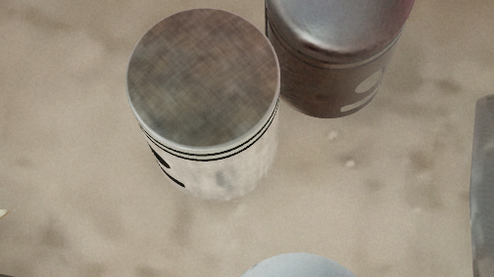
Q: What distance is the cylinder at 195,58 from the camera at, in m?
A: 0.247 m.
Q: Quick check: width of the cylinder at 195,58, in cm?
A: 5.3 cm.
